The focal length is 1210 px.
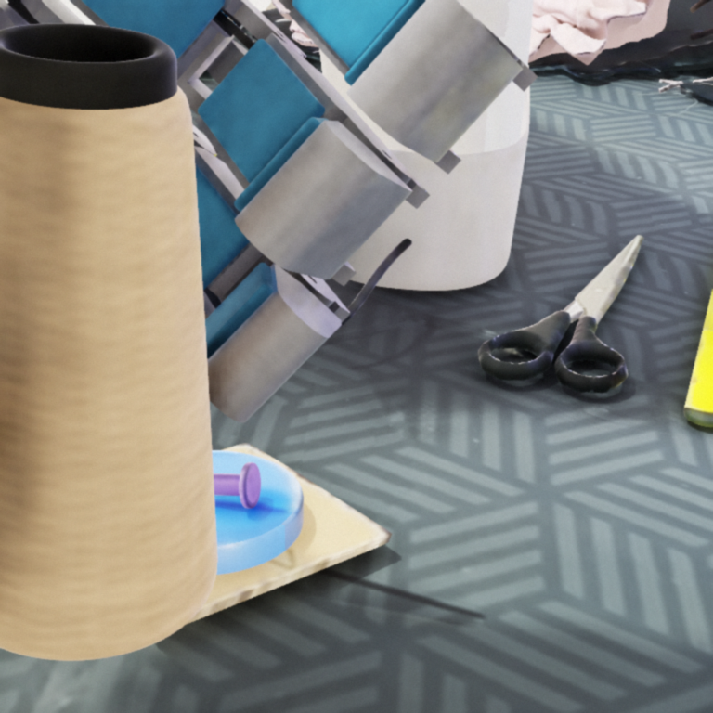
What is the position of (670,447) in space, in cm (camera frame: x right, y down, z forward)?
(10.1, 3.0, 39.2)

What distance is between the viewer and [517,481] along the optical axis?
1.218 feet

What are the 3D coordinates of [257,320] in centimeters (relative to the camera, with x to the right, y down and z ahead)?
(-1.9, -0.7, 23.5)

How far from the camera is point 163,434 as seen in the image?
210 millimetres

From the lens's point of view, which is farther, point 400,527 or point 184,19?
point 400,527

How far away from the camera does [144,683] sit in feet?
0.944

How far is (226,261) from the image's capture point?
0.875 ft

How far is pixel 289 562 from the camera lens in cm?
32.0

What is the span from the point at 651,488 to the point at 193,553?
0.618 ft

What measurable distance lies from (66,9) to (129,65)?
120 mm

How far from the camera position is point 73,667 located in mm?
291

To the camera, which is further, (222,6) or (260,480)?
(260,480)

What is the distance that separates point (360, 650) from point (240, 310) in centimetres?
10.6

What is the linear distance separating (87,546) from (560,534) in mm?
174

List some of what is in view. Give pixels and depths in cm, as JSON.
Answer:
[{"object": "purple peg", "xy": [246, 479], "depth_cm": 32.3}, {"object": "scissors", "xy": [543, 335], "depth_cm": 44.1}]

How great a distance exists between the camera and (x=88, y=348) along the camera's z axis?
196mm

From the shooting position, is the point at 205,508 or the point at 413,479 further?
the point at 413,479

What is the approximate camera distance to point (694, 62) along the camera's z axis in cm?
81.0
